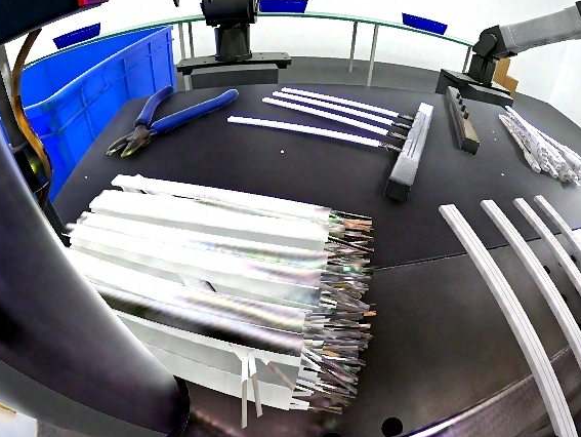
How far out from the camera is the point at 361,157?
8.92 inches

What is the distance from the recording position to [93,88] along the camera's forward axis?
30.2cm

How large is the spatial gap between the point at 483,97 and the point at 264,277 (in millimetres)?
647

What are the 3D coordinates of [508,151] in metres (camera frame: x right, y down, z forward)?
(0.266, -0.083, 0.274)

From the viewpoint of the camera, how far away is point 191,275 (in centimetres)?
11.4

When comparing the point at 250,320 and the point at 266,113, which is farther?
the point at 266,113

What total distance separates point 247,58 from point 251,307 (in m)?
0.46

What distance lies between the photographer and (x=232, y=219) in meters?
0.12

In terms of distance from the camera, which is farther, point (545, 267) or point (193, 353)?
point (545, 267)

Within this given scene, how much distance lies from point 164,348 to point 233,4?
1.478ft

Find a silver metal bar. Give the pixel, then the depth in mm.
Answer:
[398,177], 183 mm

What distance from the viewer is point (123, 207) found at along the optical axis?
0.13 m

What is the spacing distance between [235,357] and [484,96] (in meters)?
0.68

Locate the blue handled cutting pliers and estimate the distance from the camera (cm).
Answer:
[166, 123], 24.1 cm

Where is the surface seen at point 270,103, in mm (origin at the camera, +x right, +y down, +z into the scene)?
(-22, -128, 301)

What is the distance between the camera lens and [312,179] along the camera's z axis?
0.661 ft

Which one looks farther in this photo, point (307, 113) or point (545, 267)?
point (307, 113)

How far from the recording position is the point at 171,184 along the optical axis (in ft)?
0.48

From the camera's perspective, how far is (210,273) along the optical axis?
0.11 meters
